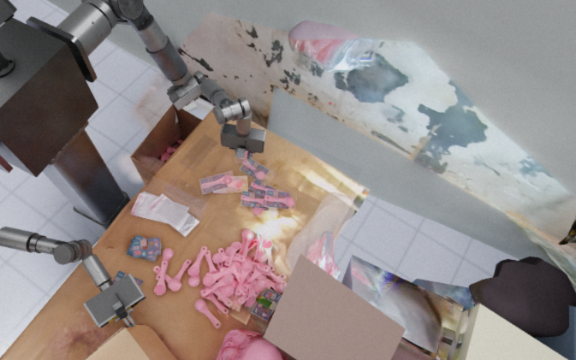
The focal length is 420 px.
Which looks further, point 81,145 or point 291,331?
point 81,145

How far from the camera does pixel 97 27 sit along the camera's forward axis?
3.716 ft

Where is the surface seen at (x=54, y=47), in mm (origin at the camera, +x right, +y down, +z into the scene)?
(-563, -320, 992)

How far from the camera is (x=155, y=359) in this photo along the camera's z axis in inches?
45.62

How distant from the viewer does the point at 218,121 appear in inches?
49.18

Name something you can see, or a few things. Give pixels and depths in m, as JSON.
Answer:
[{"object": "packaged pink spoon", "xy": [220, 182], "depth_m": 1.533}, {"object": "brown box", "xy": [359, 333], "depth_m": 1.078}]

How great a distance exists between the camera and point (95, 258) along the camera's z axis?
1.218 meters

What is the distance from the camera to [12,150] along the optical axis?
3.231 feet

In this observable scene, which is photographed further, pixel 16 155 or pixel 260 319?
pixel 260 319

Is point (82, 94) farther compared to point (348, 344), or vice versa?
point (82, 94)

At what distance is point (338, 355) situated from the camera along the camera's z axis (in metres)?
1.047

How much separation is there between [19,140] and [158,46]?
0.499m

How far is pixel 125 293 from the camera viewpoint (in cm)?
121.1

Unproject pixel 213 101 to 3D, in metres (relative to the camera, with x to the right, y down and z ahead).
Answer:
(-0.240, -0.252, 1.333)

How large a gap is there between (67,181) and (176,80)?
1.574 feet

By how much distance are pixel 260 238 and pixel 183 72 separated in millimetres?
625

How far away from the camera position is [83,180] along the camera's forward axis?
1.332 m

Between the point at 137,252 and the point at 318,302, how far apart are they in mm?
657
